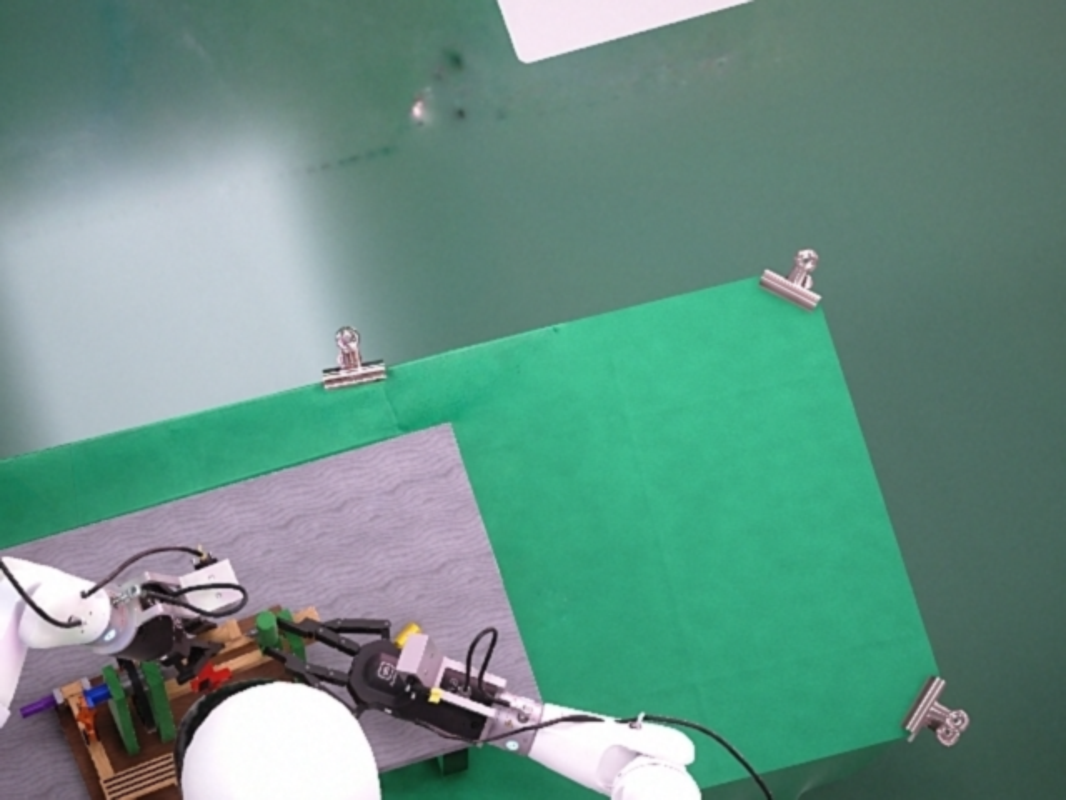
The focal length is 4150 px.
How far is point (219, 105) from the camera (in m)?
5.813
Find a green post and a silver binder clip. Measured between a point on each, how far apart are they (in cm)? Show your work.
Green post: pixel (265, 620), depth ≈ 444.5 cm
Silver binder clip: pixel (347, 355), depth ≈ 493.3 cm
Offset across the image ≈ 29.6 cm
Depth offset = 493.3 − 444.5 = 48.8 cm
Straight-line distance = √(offset across the image² + depth offset²) = √(29.6² + 48.8²) = 57.1 cm
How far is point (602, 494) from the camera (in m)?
4.879
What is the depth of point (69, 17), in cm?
586.3
